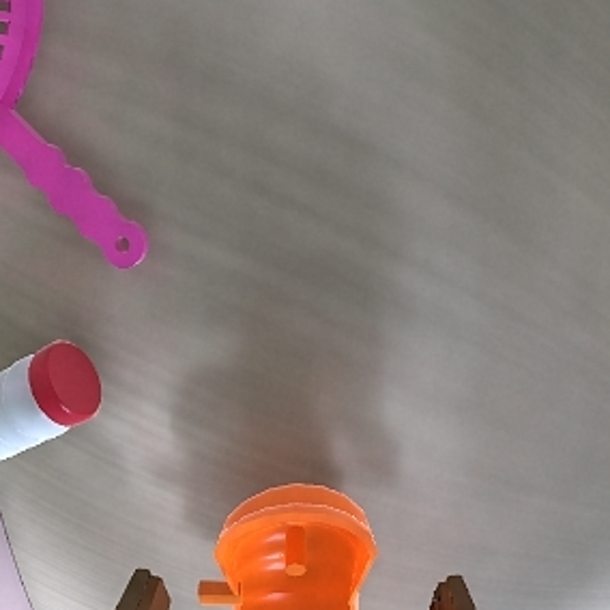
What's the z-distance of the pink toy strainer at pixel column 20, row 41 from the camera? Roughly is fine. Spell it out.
eight centimetres
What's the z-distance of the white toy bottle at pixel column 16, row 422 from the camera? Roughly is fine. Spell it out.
eight centimetres
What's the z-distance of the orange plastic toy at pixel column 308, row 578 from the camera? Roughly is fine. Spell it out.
twelve centimetres
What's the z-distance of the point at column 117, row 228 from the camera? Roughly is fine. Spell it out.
nine centimetres
